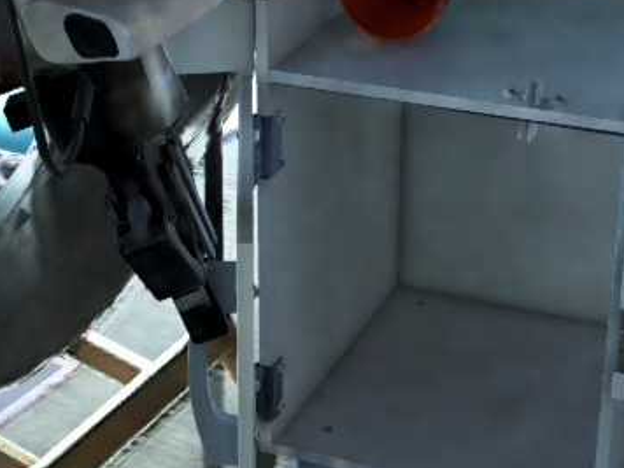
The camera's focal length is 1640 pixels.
What's the camera depth reading for the spot at pixel <528, 111>? Reply in plain English.
=> The photo places the spot at pixel <528, 111> at a depth of 101 cm.
Looking at this photo, what's the depth of the spot at pixel <120, 400>? Reply in plain English.
=> The distance between the lens and the spot at pixel <120, 400> is 242 cm.
how far the spot at pixel <574, 51> from the spot at pixel <528, 111>
Reply in plain English.
=> The estimated distance from the spot at pixel <528, 111> to the spot at pixel <574, 51> is 11 cm.
quick check: the spot at pixel <255, 132> or the spot at pixel <509, 405> closer to cam? Reply in plain English.
=> Of the spot at pixel <255, 132> and the spot at pixel <509, 405>, the lower depth value goes to the spot at pixel <255, 132>.
